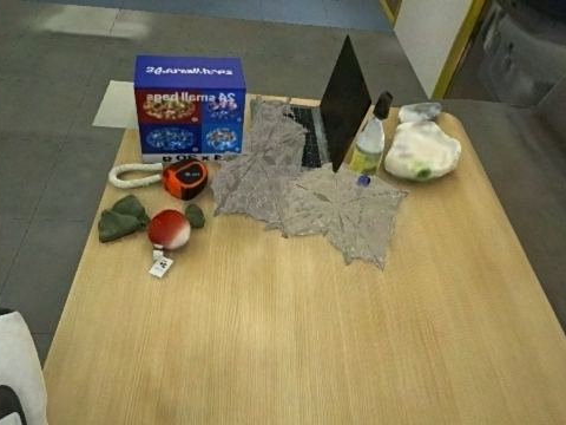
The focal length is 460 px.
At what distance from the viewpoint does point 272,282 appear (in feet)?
2.862

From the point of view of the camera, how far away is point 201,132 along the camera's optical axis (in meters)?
1.014

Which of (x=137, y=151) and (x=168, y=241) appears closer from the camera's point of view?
(x=168, y=241)

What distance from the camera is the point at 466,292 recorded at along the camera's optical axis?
920 mm

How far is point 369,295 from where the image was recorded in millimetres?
883

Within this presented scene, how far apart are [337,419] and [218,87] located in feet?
2.145

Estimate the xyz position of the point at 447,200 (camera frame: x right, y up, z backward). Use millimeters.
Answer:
(386, 29, -1102)

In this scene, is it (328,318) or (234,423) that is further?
(328,318)

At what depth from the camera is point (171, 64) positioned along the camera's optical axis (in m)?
0.980

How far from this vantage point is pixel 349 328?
82.7 centimetres

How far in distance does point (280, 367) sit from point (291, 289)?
15.6 cm

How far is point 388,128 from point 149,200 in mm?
680

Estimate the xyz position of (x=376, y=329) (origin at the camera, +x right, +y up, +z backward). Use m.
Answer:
(0.167, -0.210, -0.833)

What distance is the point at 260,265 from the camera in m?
0.897

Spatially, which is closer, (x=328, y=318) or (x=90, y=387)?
(x=90, y=387)

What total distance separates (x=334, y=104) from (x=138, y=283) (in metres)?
0.652

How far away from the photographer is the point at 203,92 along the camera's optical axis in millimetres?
942
